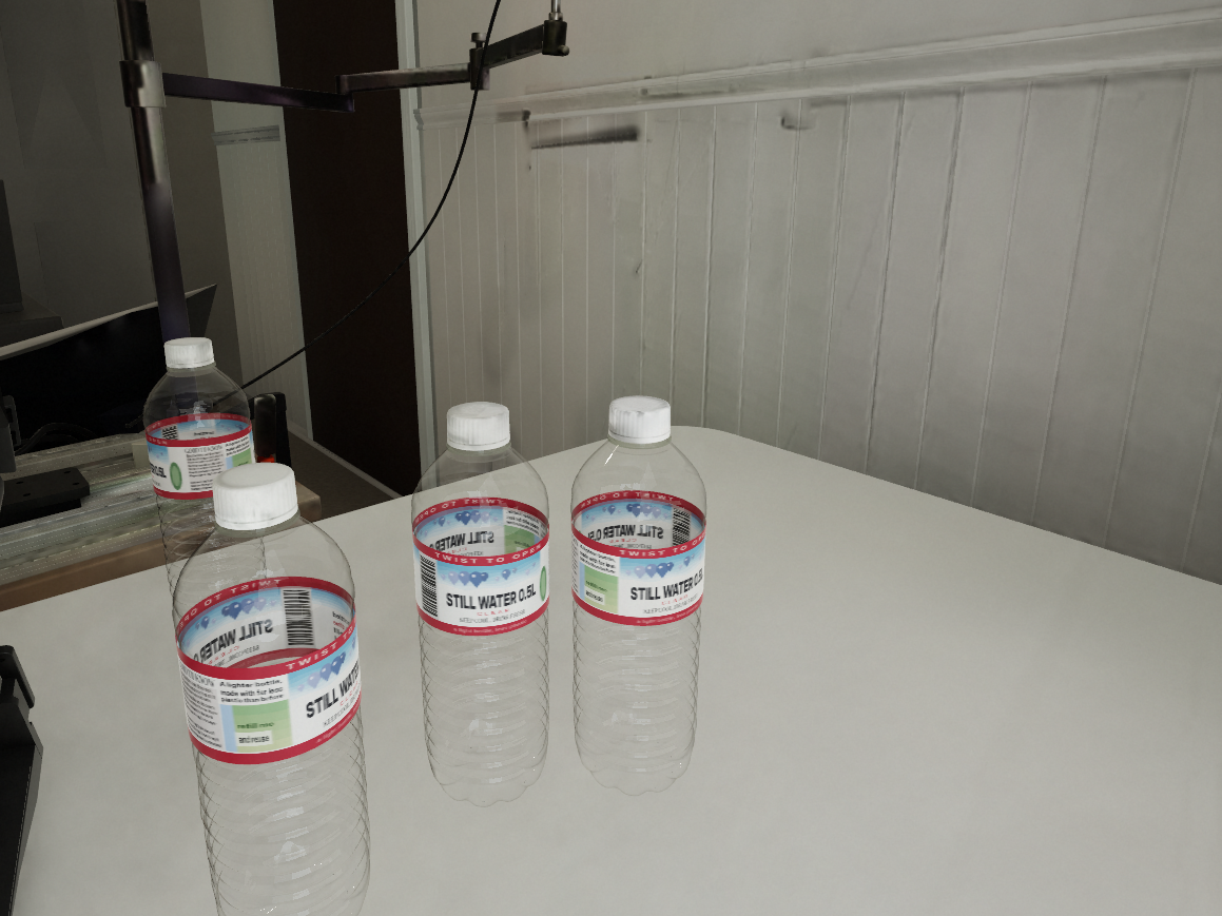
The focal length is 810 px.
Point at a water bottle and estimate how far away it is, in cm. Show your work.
Pixel: (256, 759)
Endpoints: (193, 749), (362, 727)
Apparent size = √((362 - 193)² + (749 - 727)²) = 170 px
Real size ≈ 6.0 cm
Distance = focal length · real size / apparent size = 810 · 6.0 / 170 = 28.6 cm
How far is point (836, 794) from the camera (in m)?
0.400
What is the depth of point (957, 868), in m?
0.358
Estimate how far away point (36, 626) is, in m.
0.555
